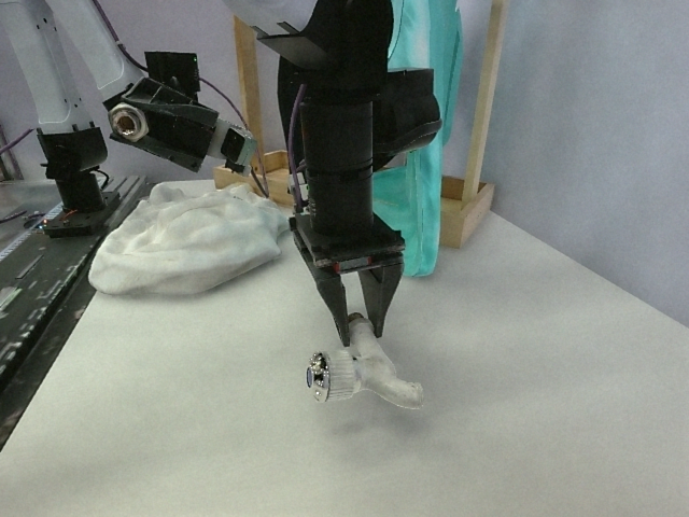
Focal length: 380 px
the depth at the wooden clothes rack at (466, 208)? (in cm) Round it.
64cm
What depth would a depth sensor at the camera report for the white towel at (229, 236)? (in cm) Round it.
52cm
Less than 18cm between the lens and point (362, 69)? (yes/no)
no
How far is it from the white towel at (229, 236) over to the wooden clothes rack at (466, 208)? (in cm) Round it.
39cm
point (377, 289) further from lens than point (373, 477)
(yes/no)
yes
